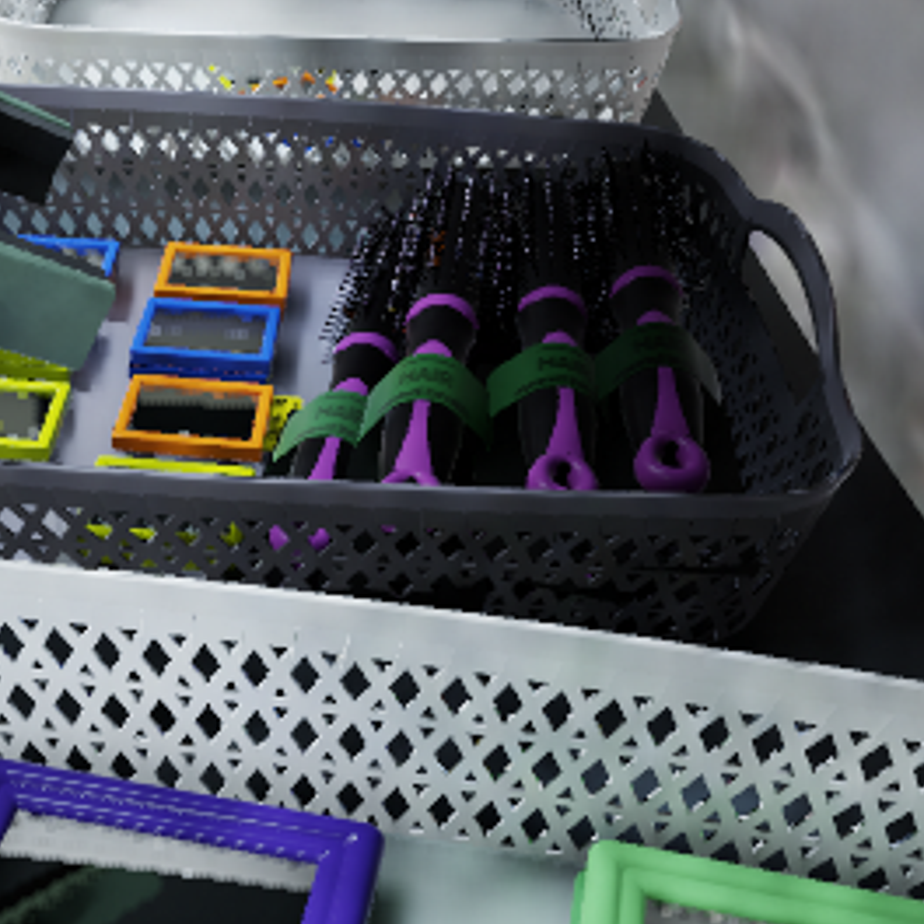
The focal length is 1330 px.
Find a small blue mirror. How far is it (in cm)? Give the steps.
Location: (211, 344)
Edge pixels: (137, 330), (275, 341)
Size in the image = sqrt((275 - 137)^2 + (341 - 330)^2) = 138 px
Actual size ≈ 5.3 cm
Distance from the camera = focal length * actual size / size in the image = 1330 * 5.3 / 138 = 51.1 cm
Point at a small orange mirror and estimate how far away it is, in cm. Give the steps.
Location: (239, 435)
Edge pixels: (119, 411), (268, 424)
Size in the image = sqrt((268 - 119)^2 + (424 - 411)^2) = 150 px
Actual size ≈ 5.3 cm
Distance from the camera = focal length * actual size / size in the image = 1330 * 5.3 / 150 = 47.0 cm
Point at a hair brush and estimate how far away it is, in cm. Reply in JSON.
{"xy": [551, 456], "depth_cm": 39.6}
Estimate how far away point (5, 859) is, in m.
0.312
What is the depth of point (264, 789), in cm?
35.5
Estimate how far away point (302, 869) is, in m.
0.314
